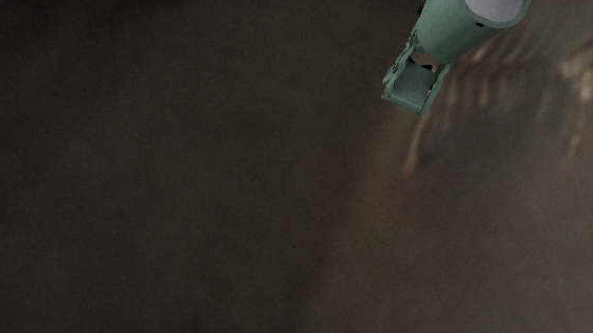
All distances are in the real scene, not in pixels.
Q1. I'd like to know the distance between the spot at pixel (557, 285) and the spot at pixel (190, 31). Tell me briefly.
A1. The distance is about 0.73 meters.

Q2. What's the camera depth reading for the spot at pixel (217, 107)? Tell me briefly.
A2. Depth: 1.71 meters.

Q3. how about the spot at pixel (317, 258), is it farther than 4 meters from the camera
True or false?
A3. false

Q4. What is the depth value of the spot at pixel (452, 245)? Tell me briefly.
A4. The spot at pixel (452, 245) sits about 1.59 meters away.

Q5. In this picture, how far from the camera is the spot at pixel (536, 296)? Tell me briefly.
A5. It's 1.55 meters away.

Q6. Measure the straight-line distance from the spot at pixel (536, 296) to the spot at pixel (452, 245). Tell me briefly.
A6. About 0.14 meters.

